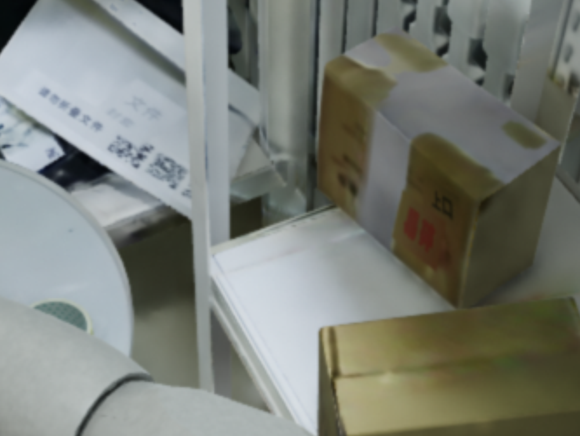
Along the optical axis, what's the offset from the brown box near [443, 384] to the white paper envelope near [89, 77], in cm?
=> The white paper envelope near [89, 77] sits 85.1 centimetres further back.
does the surface at [502, 30] sit further than 60 centimetres away from the lens
(Y/N)
=> Y
distance from camera to the surface at [359, 325], in cm?
=> About 100.0 centimetres.
